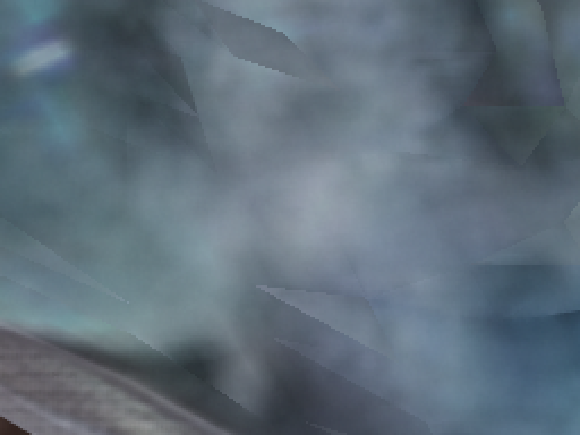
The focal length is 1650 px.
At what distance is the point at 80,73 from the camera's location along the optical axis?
12.3cm

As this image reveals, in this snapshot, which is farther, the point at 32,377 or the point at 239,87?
the point at 32,377

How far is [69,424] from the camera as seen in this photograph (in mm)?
144

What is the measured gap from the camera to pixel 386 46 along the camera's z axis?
0.12 meters

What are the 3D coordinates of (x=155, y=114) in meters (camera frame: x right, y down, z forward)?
(-0.010, -0.008, 0.121)

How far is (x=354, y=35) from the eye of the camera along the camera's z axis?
12.4 centimetres

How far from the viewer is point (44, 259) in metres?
0.13

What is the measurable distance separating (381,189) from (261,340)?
0.01 meters

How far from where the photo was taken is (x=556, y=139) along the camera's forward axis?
12.0 cm

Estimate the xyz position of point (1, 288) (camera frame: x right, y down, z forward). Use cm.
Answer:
(-2.3, 0.6, 13.1)

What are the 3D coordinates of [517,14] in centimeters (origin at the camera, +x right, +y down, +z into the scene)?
(1.7, -1.5, 12.3)

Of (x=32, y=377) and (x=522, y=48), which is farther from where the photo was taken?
(x=32, y=377)

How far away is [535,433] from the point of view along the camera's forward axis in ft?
0.44

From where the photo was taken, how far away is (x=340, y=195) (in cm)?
12.5

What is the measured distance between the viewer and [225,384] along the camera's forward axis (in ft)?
0.43

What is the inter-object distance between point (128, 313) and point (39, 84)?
0.02 m

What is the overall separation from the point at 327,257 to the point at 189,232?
0.01 metres

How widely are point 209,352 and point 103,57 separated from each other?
0.03 m

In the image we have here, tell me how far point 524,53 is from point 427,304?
0.02m
